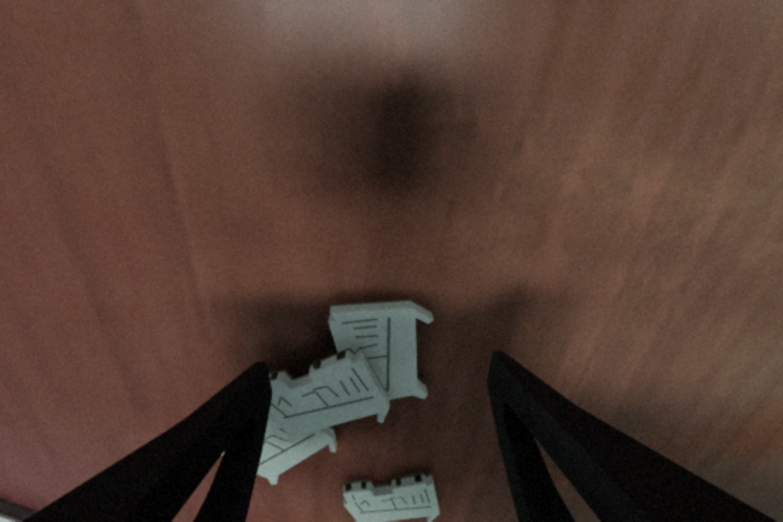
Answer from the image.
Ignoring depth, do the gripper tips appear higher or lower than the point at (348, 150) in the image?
The gripper tips are lower in the image.
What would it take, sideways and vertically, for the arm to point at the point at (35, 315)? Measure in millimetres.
Roughly 125 millimeters to the left and 3 millimeters up.
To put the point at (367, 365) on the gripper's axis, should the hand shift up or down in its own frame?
For pointing at the point at (367, 365), the required vertical shift in the tool frame is down.
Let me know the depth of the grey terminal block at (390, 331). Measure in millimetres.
132 millimeters from the camera.
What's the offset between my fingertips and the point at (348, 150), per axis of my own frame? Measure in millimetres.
Move the gripper 8 millimeters to the left, 62 millimeters up and 26 millimeters forward.
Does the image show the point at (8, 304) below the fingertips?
No.
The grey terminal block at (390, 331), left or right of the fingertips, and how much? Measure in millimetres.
About 4 millimeters to the right.
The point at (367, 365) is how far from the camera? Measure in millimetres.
Estimated at 134 millimeters.
